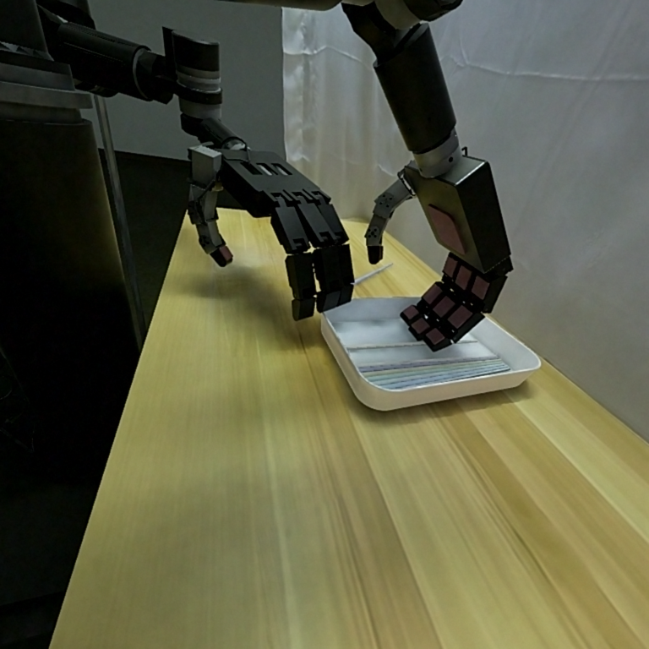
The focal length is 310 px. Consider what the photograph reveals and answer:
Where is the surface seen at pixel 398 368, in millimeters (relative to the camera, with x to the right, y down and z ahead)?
(99, 60, 415)

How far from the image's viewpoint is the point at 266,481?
26.8 centimetres

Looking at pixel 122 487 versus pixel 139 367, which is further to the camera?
pixel 139 367

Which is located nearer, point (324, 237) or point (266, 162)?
point (324, 237)

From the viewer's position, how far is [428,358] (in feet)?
1.494

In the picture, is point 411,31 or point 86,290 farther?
point 86,290

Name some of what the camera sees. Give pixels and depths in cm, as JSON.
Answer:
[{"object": "light blue chopstick", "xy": [423, 380], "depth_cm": 40.1}, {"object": "pale yellow chopstick", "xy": [370, 374], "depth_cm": 39.3}]

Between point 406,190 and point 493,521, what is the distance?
383 mm

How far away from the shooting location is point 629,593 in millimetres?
243

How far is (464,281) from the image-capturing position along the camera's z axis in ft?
1.463

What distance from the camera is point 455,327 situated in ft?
1.455

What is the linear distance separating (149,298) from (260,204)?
1666mm

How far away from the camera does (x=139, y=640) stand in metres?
0.179

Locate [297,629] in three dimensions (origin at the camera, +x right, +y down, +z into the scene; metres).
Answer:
(-0.017, 0.192, 0.194)

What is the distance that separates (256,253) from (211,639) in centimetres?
60.7

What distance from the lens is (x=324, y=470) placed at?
11.25 inches

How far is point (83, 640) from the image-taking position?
0.175 metres

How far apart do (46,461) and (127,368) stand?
0.258 metres
